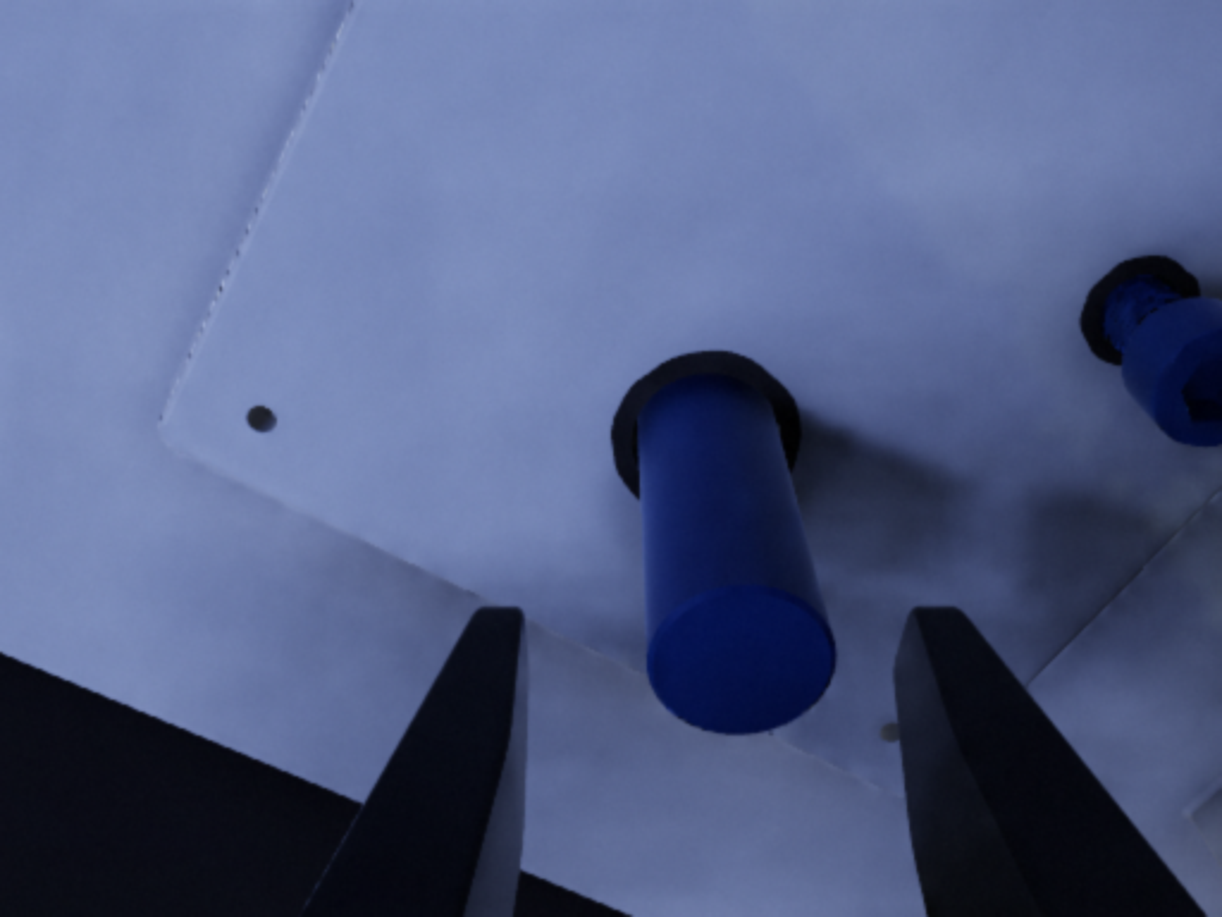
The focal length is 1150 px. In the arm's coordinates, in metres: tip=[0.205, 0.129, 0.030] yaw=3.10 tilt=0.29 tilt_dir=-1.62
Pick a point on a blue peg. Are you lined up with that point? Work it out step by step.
Blue peg: at (721, 493)
Spot straight below the gripper: (685, 426)
Offset right in the image ≈ 0.002 m
Offset up in the image ≈ 0.010 m (measured in the arm's xy plane; from this camera angle, the point appears below the landing spot)
Image right, in the arm's axes = (cos(yaw), sin(yaw)) = (cos(3.10), sin(3.10)) = (-0.999, 0.042)
Image up, in the arm's axes = (-sin(yaw), cos(yaw)) = (-0.042, -0.999)
Move = offset right × image right + offset up × image up = 0.002 × (-0.999, 0.042) + 0.010 × (-0.042, -0.999) = (-0.002, -0.010) m
New position = tip + move = (0.205, 0.129) + (-0.002, -0.010) = (0.203, 0.119) m
Length of the move = √((-0.002)² + (-0.010)²) = 0.010 m
Lined up (within 0.02 m)? 0.010 < 0.02, so yes
